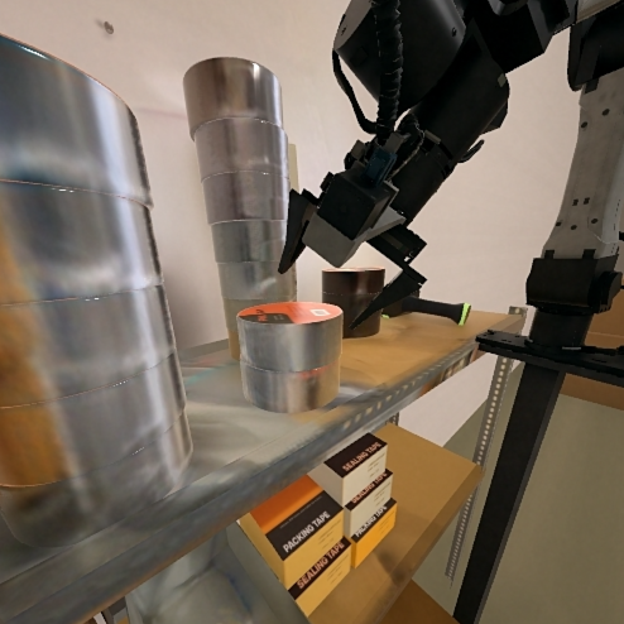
Prompt: Compared with pixel <39, 461>, is the silver tape roll at <310, 324> farther from the camera? Write 1 for yes and 0 for no.
Response: 1

Prompt: what depth is pixel <262, 542> at
[centimetres] Number only.
Response: 44

Prompt: For the log: distance between the silver tape roll at <310, 324> and pixel <57, 438>? [centimetres] Number only.
Response: 20

Prompt: distance camera pixel <57, 438>
[centimetres] Number only.
Response: 12

Prompt: Which one's nearer, pixel <192, 590> or pixel <584, 252>?
Response: pixel <584, 252>

Prompt: Could you estimate how far pixel <556, 335> is from the camera? [centimetres] Number only.
Response: 42

Prompt: Please tell me the depth of pixel <388, 503> as seen from the camera. [centimetres] Number only.
Response: 58

Prompt: What is the Euclidean distance between pixel <262, 542> and pixel <556, 335>? [centimetres] Number only.
Response: 61

